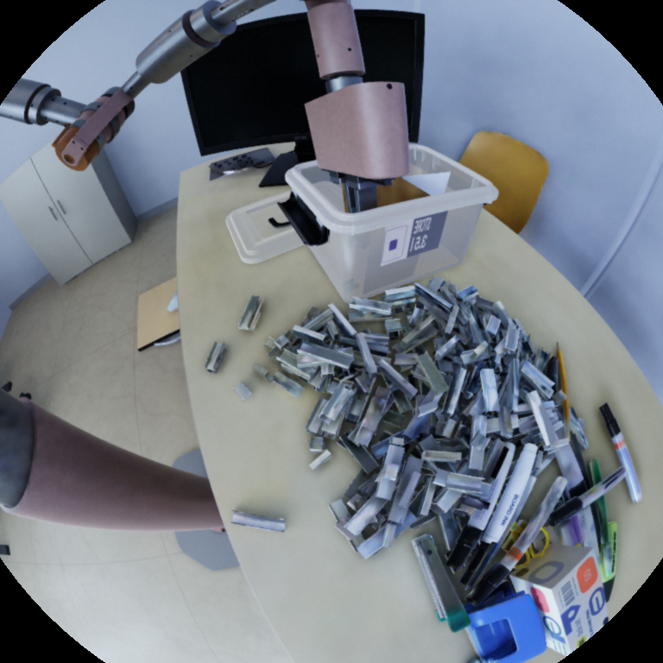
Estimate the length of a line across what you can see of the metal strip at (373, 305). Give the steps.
Physical size ≈ 4.6 cm
Endpoints: (350, 301), (390, 309)
Apparent size = √((390 − 350)² + (309 − 301)²) = 41 px
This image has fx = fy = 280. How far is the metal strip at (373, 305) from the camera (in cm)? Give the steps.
Distance = focal length × physical size / apparent size = 280 × 4.6 / 41 = 31.4 cm
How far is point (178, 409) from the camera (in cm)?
104.8
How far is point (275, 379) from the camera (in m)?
0.29
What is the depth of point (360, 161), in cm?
19.9
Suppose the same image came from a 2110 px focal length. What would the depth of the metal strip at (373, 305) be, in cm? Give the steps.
Distance = focal length × physical size / apparent size = 2110 × 4.6 / 41 = 236.7 cm
